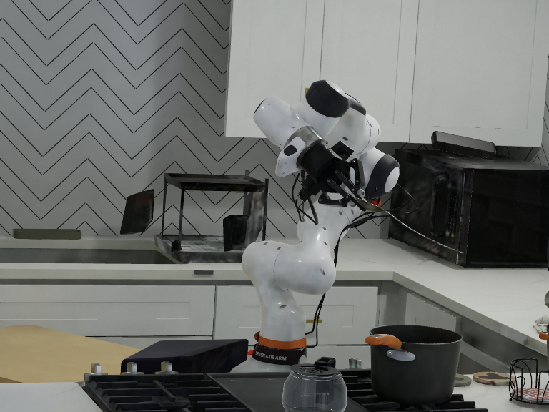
how far between the coaster at 505,380 and the gas stove at 105,384
I need it in centimetres. A rough figure will do.

92

What distance is the surface at 340,306 from the camera at (centimetres)? A rough figure will do.

517

How far does the coaster at 505,380 lie from the point of view of this shot (centimetres)? A rough figure will do.

373

Find the distance between the dark grey saucepan at 426,361 and the camera. I need it in centimetres. A rough figure will do.

334

In this picture, how far from the camera is the surface at 409,405 (centimetres)? A rough figure will do.

353

Which is closer: the surface at 526,191, the gas stove at 105,384?

gas stove at 105,384

What's the camera's distance to the surface at 179,278 (centimetres)? A rough figure will do.

498

How far away from the viewer does the surface at 481,334 sit (centimetres)? A rough figure will do.

463

